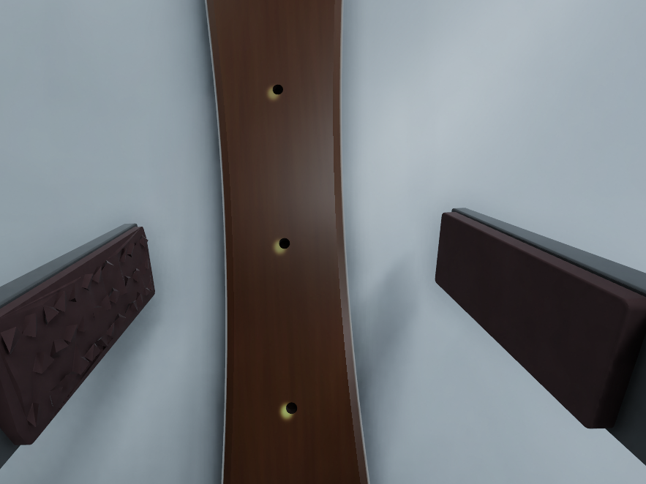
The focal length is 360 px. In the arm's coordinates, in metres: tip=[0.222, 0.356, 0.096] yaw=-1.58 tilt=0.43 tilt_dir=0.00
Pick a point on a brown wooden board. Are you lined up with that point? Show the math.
Brown wooden board: pixel (273, 193)
Where the gripper would land: (293, 257)
Error right in the image ≈ -0.005 m
Error up in the image ≈ 0.020 m
Image right, in the arm's axes = (cos(yaw), sin(yaw)) = (cos(-1.58), sin(-1.58)) = (-0.009, -1.000)
Image up, in the arm's axes = (-sin(yaw), cos(yaw)) = (1.000, -0.009)
Move = error right × image right + error up × image up = -0.005 × (-0.009, -1.000) + 0.020 × (1.000, -0.009) = (0.020, 0.005) m
New position = tip + move = (0.222, 0.356) + (0.020, 0.005) = (0.242, 0.361) m
Length of the move = √(0.020² + 0.005²) = 0.021 m
Lined up (within 0.02 m)? 0.021 ≥ 0.02, so no
